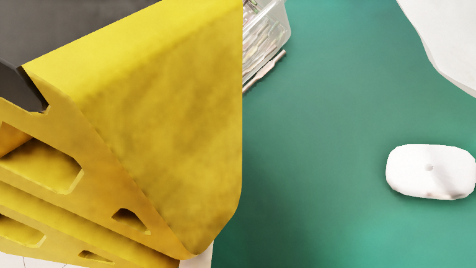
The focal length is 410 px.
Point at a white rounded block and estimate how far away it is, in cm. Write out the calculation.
Position in the image: (412, 176)
Endpoints: (429, 198), (433, 144)
Apparent size = sqrt((433 - 429)^2 + (198 - 144)^2) = 54 px
Real size ≈ 2.3 cm
Distance = focal length * real size / apparent size = 410 * 2.3 / 54 = 17.5 cm
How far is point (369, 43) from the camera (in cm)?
22.2
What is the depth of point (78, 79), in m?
0.039
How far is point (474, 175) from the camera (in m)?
0.163
